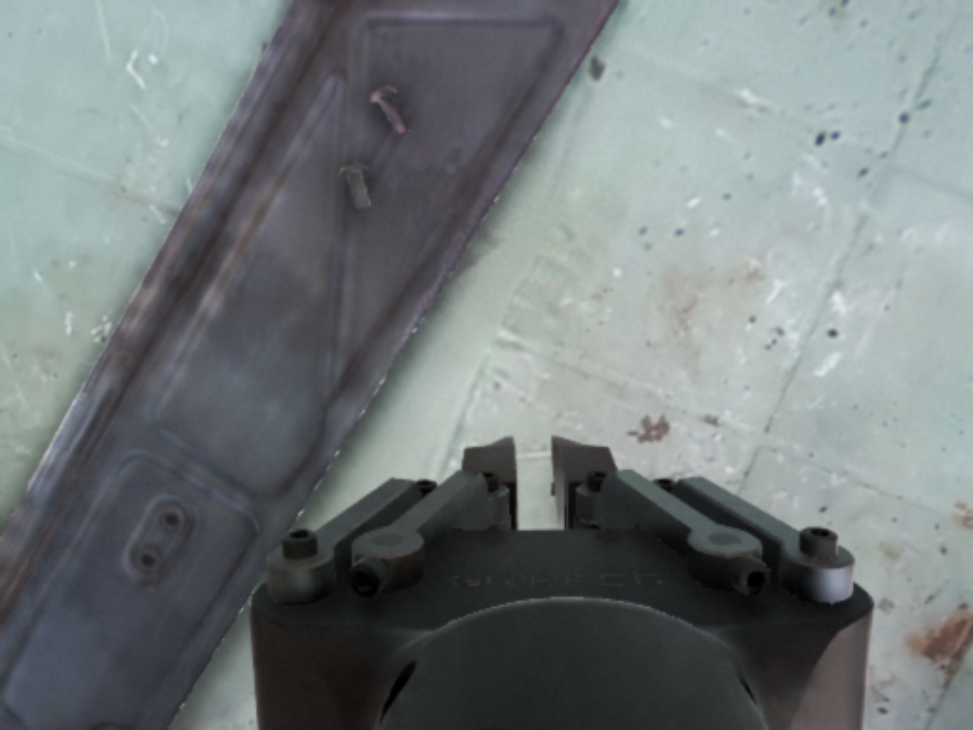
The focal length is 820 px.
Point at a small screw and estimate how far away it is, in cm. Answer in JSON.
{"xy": [362, 192], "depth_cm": 25.0}
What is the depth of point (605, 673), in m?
0.079
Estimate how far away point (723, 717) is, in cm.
7.9
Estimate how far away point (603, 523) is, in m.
0.161
